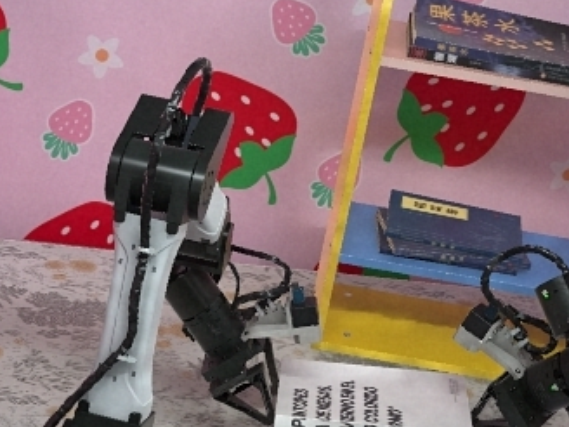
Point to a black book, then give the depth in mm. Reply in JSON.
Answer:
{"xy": [465, 61], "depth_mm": 1726}

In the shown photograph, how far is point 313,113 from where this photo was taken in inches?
81.11

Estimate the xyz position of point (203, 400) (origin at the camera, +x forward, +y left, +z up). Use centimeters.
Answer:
(169.1, 9.8, -22.7)

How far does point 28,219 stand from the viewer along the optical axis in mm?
2060

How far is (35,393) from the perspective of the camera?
1637mm

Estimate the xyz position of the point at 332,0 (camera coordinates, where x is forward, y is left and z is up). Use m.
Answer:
(2.001, -0.066, 0.298)

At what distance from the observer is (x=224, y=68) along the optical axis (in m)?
2.02

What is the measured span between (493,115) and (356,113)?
0.36 m

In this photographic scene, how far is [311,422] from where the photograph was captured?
1550 mm

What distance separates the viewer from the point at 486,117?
2095 mm

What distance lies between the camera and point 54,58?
77.85 inches

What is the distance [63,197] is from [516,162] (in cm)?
67.6

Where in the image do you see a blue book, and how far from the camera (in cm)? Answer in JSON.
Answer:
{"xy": [472, 223], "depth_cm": 190.6}

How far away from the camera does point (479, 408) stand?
5.253 ft

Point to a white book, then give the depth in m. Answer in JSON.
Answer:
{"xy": [379, 396], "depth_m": 1.614}

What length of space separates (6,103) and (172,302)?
566 mm
